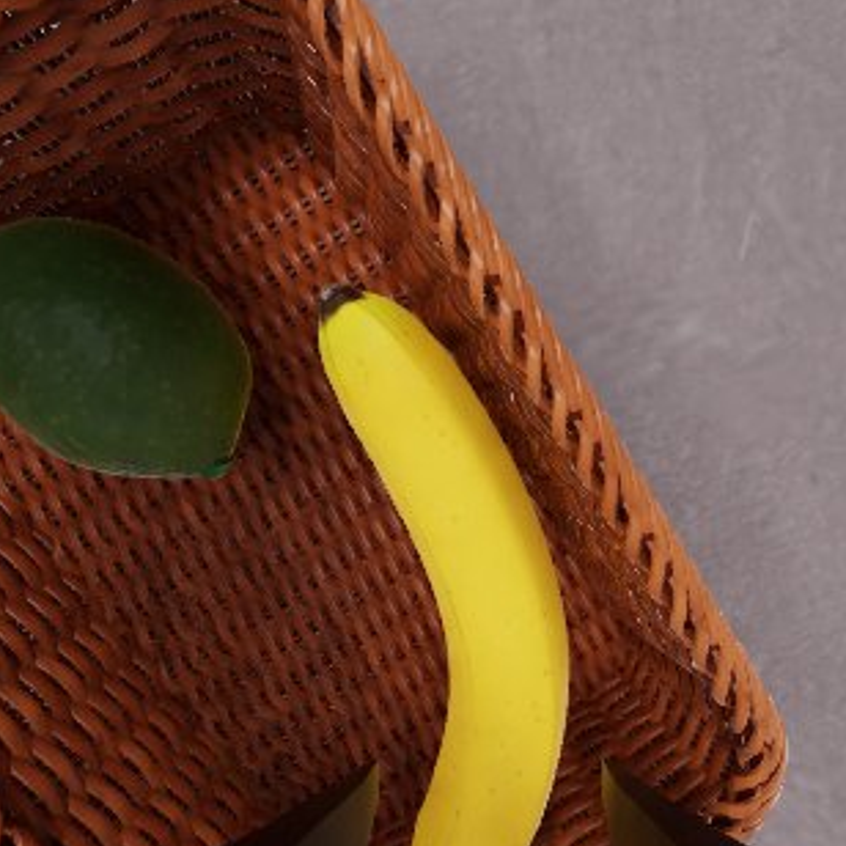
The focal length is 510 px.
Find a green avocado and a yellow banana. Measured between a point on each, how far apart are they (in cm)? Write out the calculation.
Green avocado: pixel (28, 322), depth ≈ 11.0 cm
Yellow banana: pixel (449, 457), depth ≈ 14.4 cm
Gap across the image ≈ 9.3 cm
Depth gap = 14.4 - 11.0 = 3.4 cm
Straight-line distance = √(gap across the image² + depth gap²) = √(9.3² + 3.4²) = 9.9 cm
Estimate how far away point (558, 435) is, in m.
0.131
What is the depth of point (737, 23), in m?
0.182
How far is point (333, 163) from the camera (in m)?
0.166
